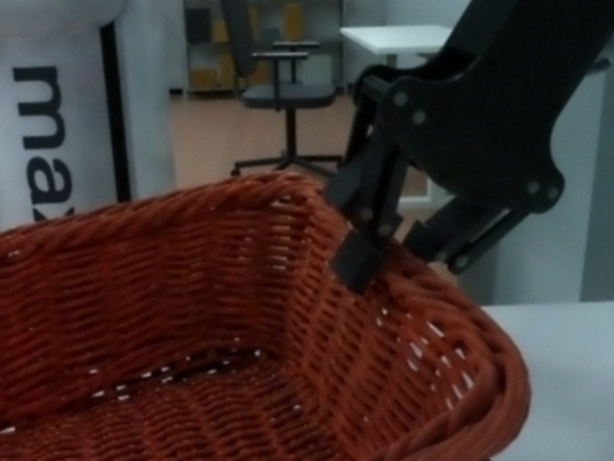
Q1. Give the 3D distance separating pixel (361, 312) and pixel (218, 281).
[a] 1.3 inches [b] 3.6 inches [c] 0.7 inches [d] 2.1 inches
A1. b

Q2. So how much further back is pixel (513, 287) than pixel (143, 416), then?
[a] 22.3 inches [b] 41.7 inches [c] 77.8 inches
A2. b

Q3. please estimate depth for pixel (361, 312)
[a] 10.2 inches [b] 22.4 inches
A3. a

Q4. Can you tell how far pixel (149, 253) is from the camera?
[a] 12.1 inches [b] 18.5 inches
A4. a

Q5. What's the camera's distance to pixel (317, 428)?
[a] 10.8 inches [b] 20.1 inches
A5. a

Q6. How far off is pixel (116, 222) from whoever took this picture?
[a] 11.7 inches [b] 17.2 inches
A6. a

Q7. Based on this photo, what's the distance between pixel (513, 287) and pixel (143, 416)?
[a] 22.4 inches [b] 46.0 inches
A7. b

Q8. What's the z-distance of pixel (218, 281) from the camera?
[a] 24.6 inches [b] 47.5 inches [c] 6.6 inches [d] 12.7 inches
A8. d

